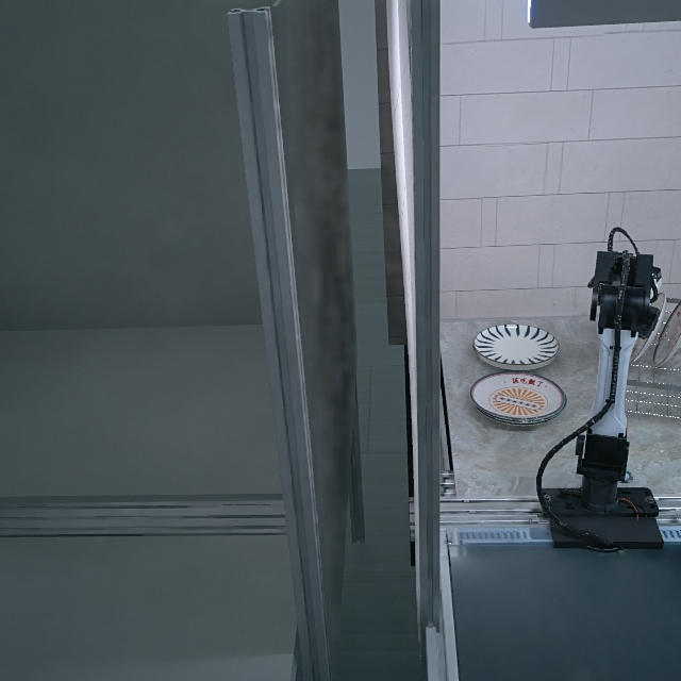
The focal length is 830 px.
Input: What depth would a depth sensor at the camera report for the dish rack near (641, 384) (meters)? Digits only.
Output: 1.7
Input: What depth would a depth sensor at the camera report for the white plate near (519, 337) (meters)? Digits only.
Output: 2.0
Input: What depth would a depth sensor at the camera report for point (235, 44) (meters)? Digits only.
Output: 0.8
